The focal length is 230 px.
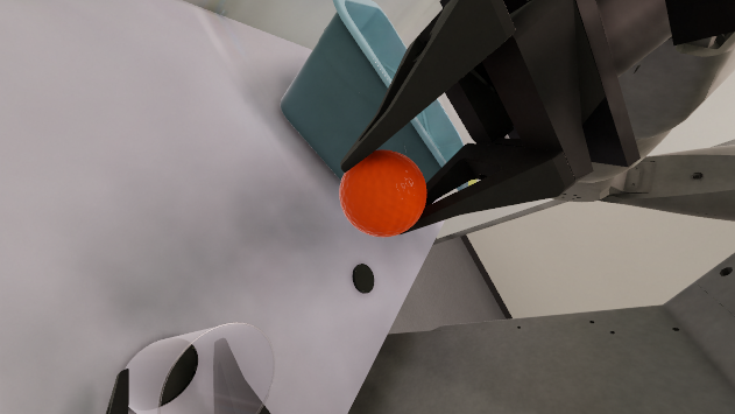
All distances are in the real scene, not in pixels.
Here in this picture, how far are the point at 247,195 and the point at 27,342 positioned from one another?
186 millimetres

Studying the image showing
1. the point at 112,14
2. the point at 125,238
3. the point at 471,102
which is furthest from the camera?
the point at 112,14

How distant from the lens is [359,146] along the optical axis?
99 mm

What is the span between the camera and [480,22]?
2.81 inches

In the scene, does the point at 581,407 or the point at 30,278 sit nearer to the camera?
the point at 30,278

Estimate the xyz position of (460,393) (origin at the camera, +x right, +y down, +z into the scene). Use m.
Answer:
(0.108, 0.216, 0.266)

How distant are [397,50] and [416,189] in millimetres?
462

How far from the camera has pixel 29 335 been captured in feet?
0.479

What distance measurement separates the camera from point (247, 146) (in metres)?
0.316

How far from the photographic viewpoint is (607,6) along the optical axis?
8.1cm

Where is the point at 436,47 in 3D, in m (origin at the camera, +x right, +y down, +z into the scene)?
(0.023, -0.053, 0.076)

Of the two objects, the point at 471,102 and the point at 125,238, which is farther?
the point at 125,238

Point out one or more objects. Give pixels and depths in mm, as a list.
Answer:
- black round cap [359,276]: 369 mm
- orange golf ball [380,188]: 95 mm

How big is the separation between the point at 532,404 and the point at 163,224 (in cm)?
39.1

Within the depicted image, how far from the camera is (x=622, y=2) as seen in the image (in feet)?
0.264

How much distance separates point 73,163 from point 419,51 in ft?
0.918

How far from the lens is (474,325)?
0.351 metres

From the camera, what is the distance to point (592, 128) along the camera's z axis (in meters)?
0.099
